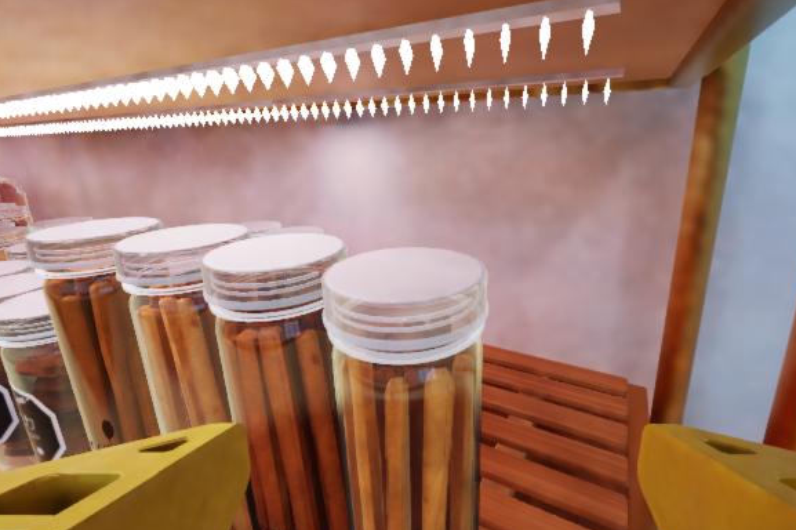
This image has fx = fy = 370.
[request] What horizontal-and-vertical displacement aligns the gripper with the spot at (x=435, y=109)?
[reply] Shift it 0.0 cm left and 10.1 cm up.
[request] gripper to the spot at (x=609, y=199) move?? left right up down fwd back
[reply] It's 17.9 cm right, 0.5 cm up and 31.8 cm forward.
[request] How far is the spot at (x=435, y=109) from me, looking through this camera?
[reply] 44.2 cm.
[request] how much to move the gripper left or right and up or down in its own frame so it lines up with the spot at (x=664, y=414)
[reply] To line the gripper up with the spot at (x=664, y=414) in its own frame, it should move 20.1 cm right and 17.1 cm down.
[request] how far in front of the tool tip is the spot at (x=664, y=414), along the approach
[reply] 21.7 cm in the pointing direction.
